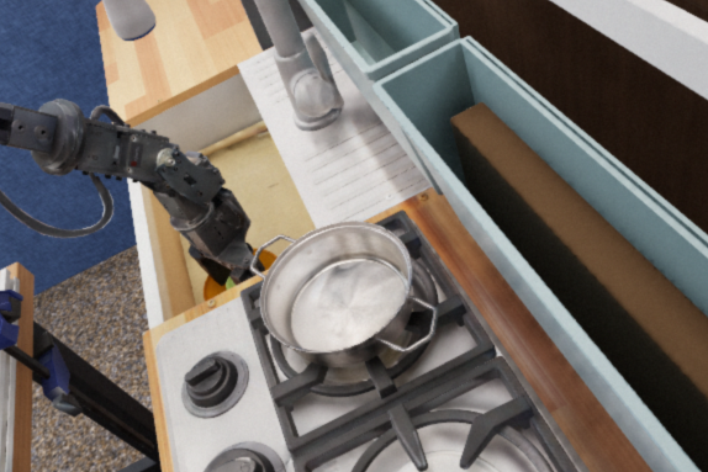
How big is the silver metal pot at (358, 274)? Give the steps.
True size ≈ 9.8 cm
Opposite edges: (260, 311), (411, 279)
Size in pixels = √((411 − 260)² + (311 − 279)²) = 154 px
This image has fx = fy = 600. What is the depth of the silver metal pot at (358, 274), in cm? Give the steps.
Depth = focal length × true size ÷ size in pixels = 600 × 9.8 ÷ 154 = 38.2 cm
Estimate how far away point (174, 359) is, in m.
0.43
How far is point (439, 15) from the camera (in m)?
0.33
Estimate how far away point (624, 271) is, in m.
0.23
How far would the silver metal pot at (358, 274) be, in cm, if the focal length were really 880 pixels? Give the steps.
Depth = focal length × true size ÷ size in pixels = 880 × 9.8 ÷ 154 = 56.0 cm
